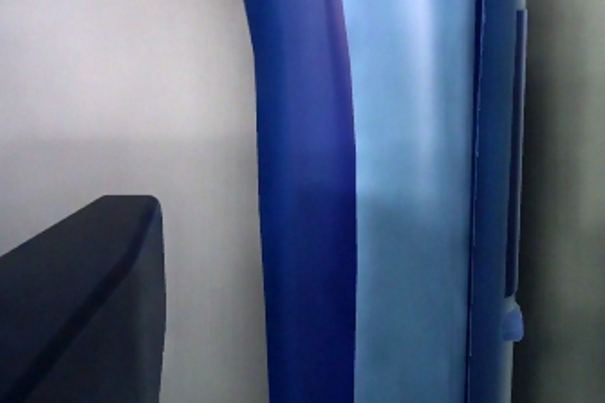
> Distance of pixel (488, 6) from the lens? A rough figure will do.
It's about 11 cm away.
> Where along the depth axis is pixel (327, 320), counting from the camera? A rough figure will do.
Roughly 11 cm.
